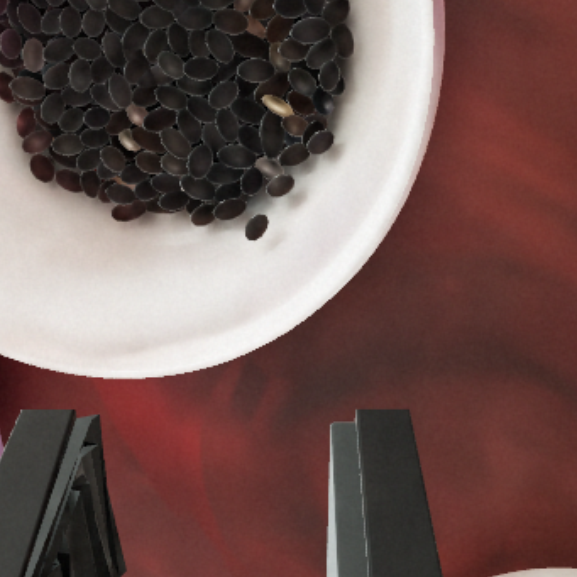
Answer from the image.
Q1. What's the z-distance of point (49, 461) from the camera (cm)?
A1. 10.1 cm

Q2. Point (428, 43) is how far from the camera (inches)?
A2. 5.3 in

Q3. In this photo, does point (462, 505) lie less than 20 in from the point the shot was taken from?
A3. yep

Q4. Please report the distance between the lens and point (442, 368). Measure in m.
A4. 0.219 m

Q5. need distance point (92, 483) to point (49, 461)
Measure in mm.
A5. 6 mm

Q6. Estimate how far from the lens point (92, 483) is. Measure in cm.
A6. 10.4 cm

